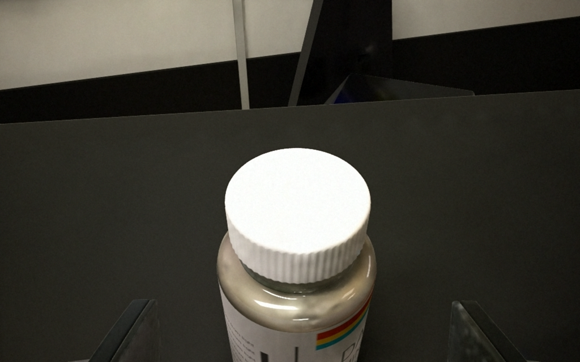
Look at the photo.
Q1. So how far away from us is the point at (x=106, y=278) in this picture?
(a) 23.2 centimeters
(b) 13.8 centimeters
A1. a

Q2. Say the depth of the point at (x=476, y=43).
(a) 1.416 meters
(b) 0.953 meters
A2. a

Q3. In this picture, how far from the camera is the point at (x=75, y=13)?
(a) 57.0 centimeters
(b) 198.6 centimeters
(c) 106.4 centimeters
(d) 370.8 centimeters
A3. c

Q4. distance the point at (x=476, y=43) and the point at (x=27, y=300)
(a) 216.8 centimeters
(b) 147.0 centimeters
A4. b

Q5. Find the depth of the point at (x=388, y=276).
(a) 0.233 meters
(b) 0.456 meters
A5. a

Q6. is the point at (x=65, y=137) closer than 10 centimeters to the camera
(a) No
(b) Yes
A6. a

